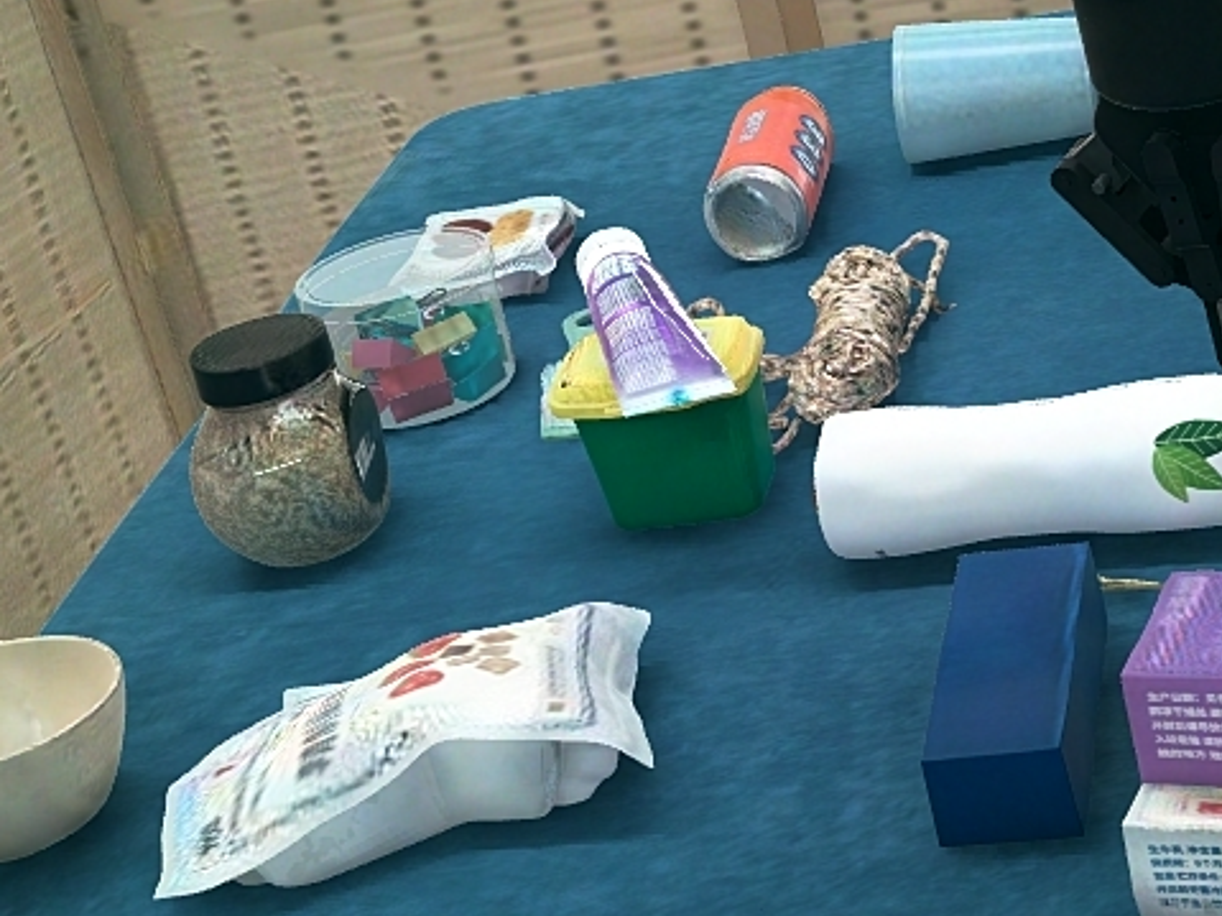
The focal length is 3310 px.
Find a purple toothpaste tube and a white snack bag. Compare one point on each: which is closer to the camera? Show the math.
Purple toothpaste tube: at (628, 281), depth ≈ 145.6 cm
White snack bag: at (383, 746), depth ≈ 123.3 cm
Compare the depths: 123.3 < 145.6
Answer: white snack bag
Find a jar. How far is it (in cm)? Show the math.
Position in the image: (297, 483)
Edge pixels: (197, 507), (384, 442)
Span in the image = √((384 - 197)² + (507 - 442)²) = 198 px
Actual span ≈ 9.4 cm
Distance = focal length × actual span / span in the image = 3310 × 9.4 / 198 = 157.1 cm
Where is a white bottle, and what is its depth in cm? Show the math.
Position in the image: (1133, 460)
Edge pixels: (1056, 398), (1068, 532)
Span in the image = √((1068 - 1056)² + (532 - 398)²) = 135 px
Actual span ≈ 5.5 cm
Distance = focal length × actual span / span in the image = 3310 × 5.5 / 135 = 134.9 cm
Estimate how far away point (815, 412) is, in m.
1.502
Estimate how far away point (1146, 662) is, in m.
1.074
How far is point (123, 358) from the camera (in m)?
2.478
